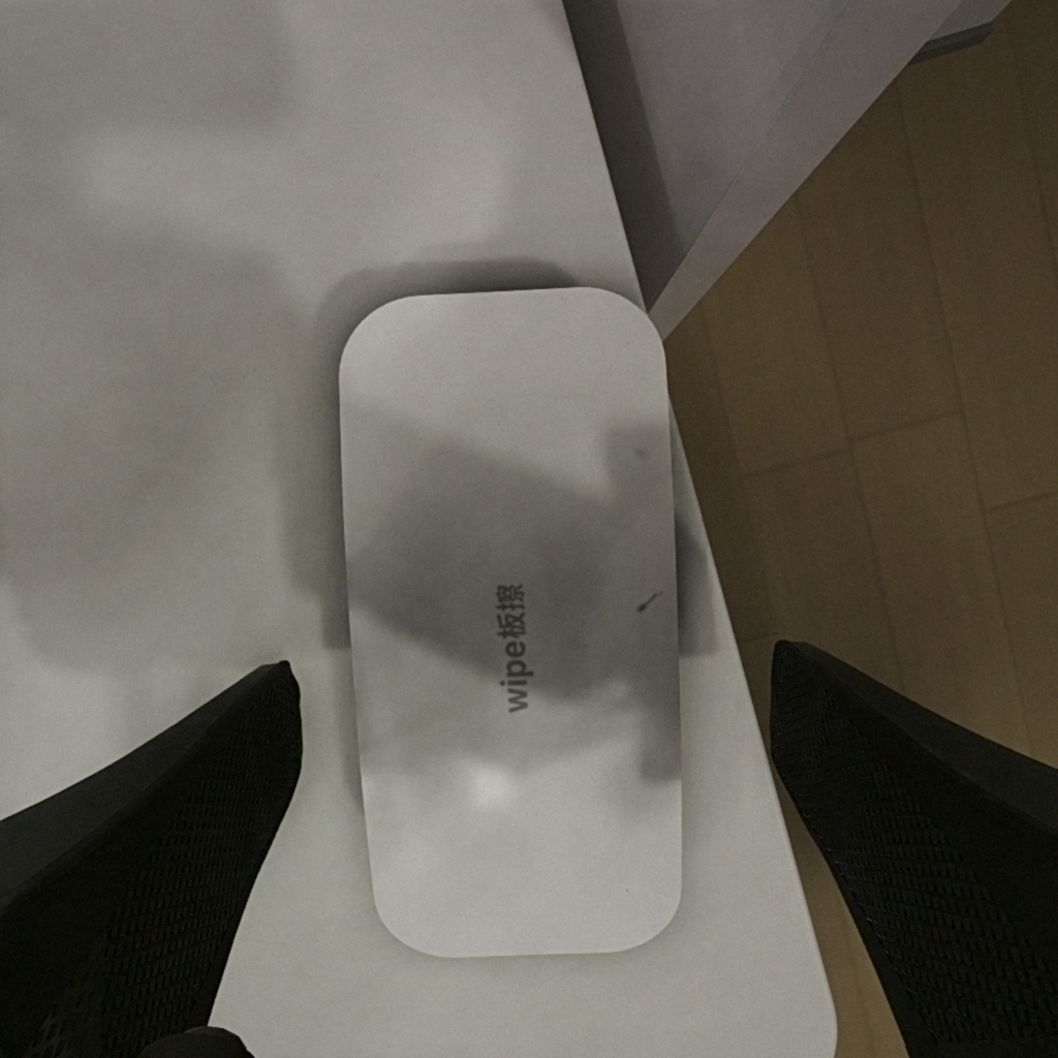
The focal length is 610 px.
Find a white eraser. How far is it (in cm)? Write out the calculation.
Position in the image: (543, 425)
Edges: (498, 291), (527, 954)
Span in pixels = sqrt((527 - 498)**2 + (954 - 291)**2) = 664 px
True span ~ 12.8 cm
Depth = focal length * true span / span in pixels = 610 * 12.8 / 664 = 11.8 cm
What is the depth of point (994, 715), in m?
0.92
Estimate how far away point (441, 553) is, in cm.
10.9
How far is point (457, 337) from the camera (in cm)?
11.1
